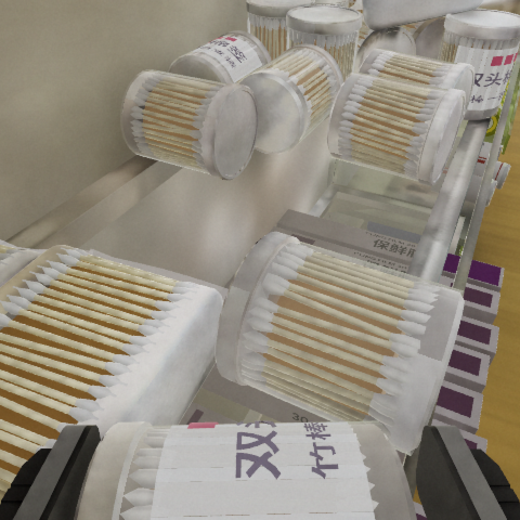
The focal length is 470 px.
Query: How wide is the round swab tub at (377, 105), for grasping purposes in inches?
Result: The round swab tub at (377, 105): about 2.2 inches.
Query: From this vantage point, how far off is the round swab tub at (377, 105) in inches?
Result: The camera is 11.2 inches from the round swab tub at (377, 105).
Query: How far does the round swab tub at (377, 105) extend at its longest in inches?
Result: My estimate is 3.3 inches.
